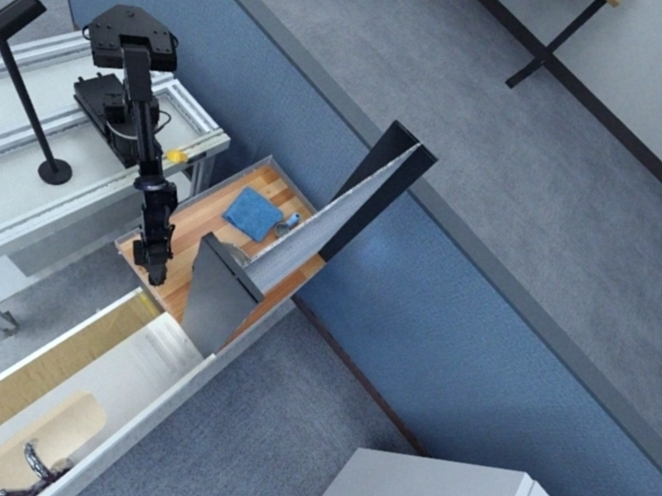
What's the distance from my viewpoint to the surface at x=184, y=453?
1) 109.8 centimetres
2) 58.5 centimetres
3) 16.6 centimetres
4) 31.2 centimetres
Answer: 1
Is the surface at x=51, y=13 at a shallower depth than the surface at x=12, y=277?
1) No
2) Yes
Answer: 1
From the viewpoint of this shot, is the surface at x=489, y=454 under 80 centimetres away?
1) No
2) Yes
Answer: 1
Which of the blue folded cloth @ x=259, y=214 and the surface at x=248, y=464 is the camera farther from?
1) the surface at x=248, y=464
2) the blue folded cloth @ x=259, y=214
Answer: 1
